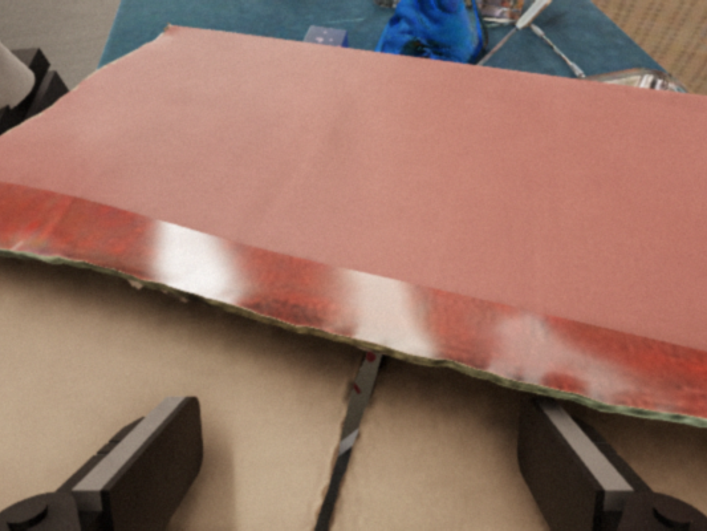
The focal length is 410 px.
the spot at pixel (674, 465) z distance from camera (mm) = 105
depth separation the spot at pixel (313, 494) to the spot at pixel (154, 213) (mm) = 23
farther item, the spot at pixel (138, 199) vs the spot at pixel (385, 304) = spot at pixel (138, 199)
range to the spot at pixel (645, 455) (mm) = 108
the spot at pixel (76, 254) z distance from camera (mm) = 121
